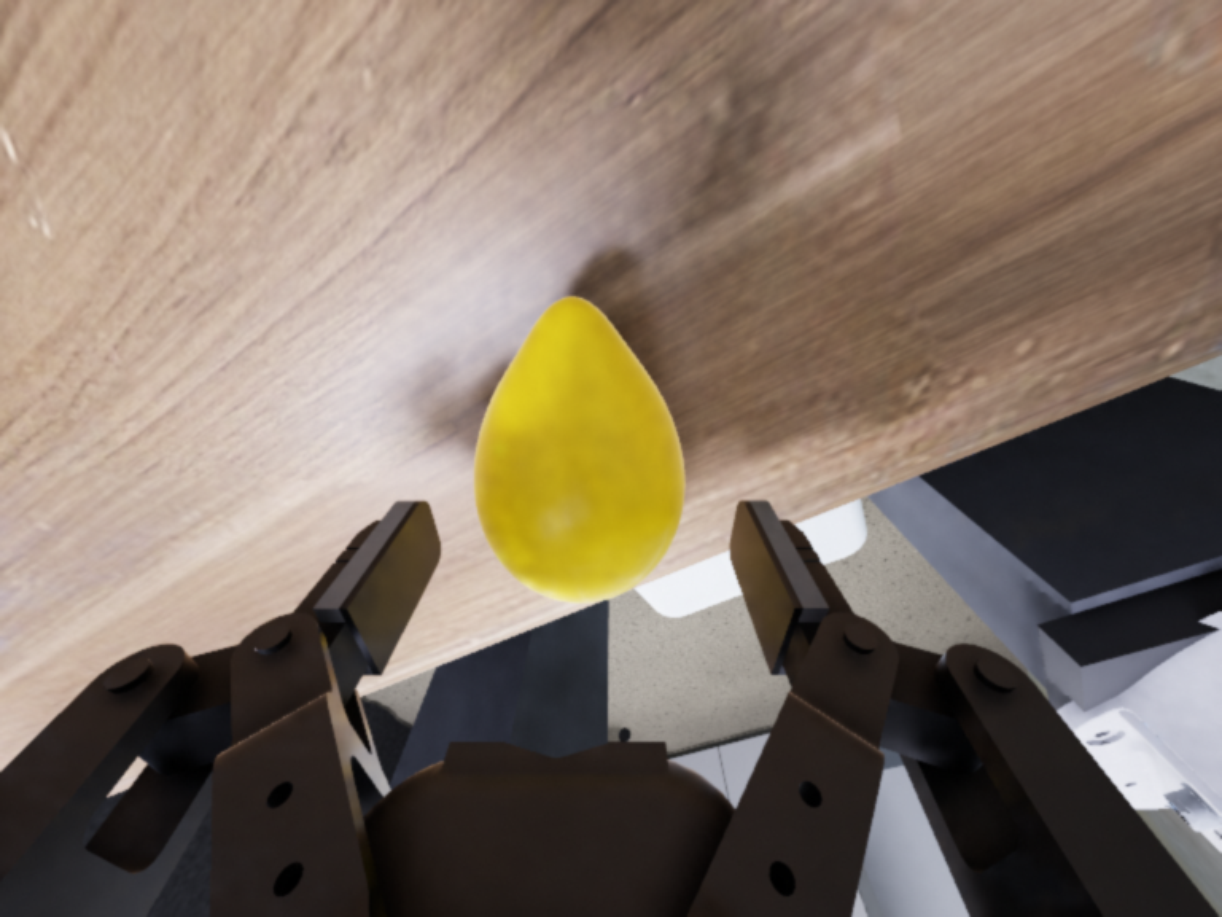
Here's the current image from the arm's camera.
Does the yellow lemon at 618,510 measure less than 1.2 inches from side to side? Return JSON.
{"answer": false}
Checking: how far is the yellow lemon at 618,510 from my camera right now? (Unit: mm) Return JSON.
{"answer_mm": 87}
